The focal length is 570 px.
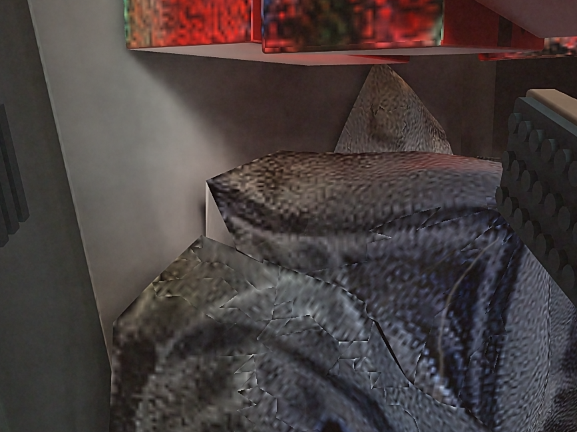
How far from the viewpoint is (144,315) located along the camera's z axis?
188 millimetres

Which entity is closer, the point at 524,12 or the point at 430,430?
the point at 524,12

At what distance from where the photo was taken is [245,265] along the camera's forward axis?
7.76 inches

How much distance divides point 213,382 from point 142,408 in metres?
0.03

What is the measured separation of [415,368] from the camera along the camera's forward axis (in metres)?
0.20

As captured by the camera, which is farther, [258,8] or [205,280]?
[205,280]

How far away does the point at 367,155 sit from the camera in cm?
22.7

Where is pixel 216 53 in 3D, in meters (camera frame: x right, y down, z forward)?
(-0.027, -0.061, 0.216)

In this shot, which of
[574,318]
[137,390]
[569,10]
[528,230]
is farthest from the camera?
[574,318]

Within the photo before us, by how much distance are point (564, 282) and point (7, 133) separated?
81mm

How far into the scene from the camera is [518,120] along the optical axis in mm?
86

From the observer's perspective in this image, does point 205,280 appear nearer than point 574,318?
Yes

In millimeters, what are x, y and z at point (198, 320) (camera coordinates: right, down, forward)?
(-30, 35, 189)

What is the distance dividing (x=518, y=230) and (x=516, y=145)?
0.043ft

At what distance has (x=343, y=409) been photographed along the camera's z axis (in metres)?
0.18

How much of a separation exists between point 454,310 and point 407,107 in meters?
0.20

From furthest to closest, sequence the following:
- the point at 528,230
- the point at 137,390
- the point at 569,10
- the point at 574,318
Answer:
the point at 574,318
the point at 137,390
the point at 569,10
the point at 528,230

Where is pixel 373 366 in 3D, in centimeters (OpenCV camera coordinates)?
(2.9, 5.2, 19.7)

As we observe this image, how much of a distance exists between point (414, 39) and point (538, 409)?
16.2cm

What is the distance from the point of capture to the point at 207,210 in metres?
0.23

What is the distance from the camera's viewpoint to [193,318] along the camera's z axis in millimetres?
190

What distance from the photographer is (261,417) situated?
0.584ft

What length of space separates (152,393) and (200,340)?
0.02 metres
